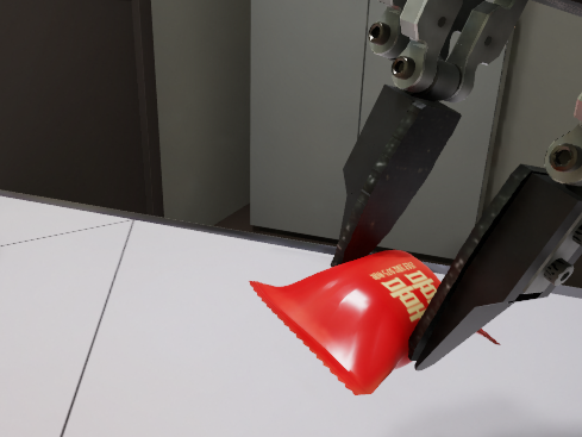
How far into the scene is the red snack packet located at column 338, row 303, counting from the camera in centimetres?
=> 14.2
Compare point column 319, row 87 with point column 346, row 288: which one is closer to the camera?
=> point column 346, row 288
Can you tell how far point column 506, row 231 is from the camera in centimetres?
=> 12.1
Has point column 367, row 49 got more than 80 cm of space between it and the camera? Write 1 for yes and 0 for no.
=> 1
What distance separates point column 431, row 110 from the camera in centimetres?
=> 14.2
